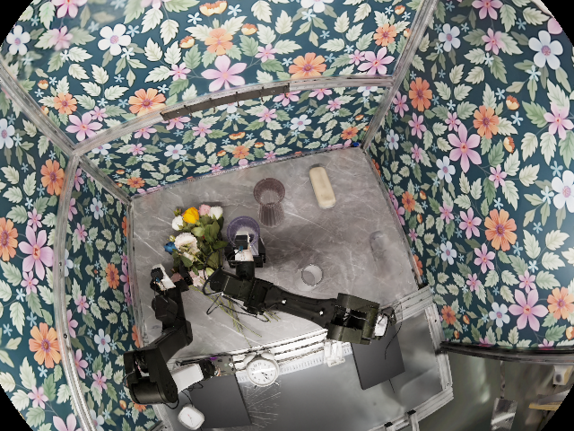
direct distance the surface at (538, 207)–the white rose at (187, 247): 1060 mm
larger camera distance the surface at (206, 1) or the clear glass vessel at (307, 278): The clear glass vessel at (307, 278)
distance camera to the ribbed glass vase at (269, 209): 745 mm
